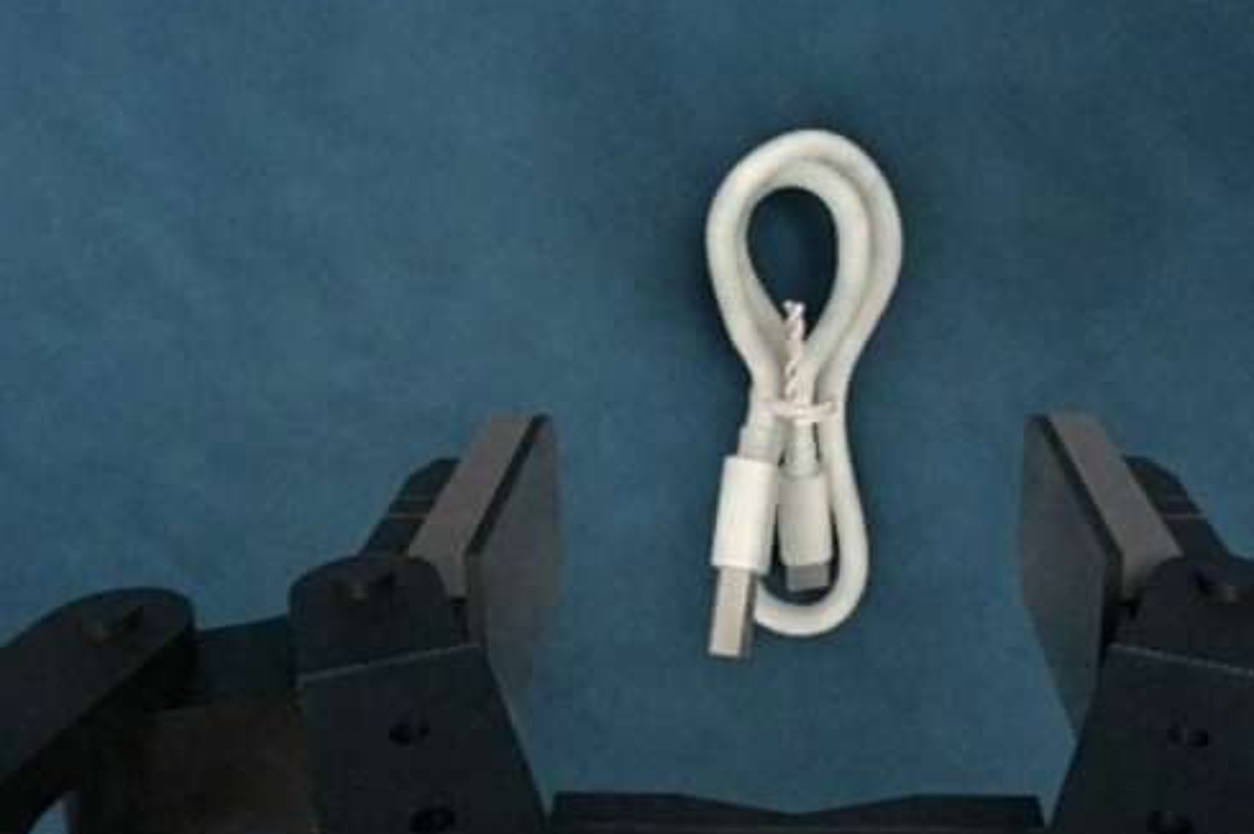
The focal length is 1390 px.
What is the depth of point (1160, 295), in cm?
20.5
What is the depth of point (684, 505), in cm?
21.7
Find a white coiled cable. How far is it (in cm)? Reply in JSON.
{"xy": [858, 292], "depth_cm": 18.6}
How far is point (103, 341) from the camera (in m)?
0.212
